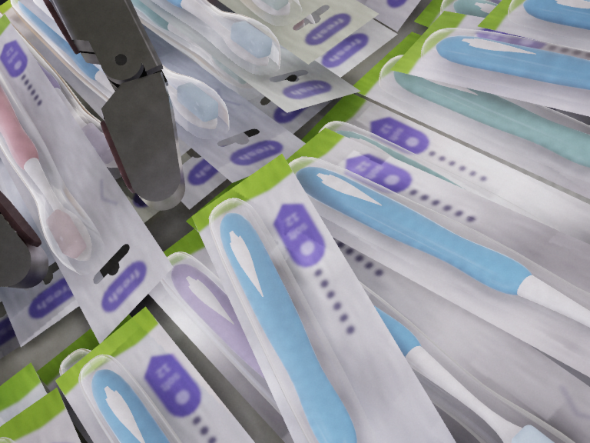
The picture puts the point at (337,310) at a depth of thirty-one centimetres.
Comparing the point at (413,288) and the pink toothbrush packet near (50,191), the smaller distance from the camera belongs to the point at (413,288).
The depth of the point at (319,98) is forty centimetres.
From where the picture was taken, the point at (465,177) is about thirty-seven centimetres away.
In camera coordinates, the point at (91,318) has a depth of thirty-seven centimetres.
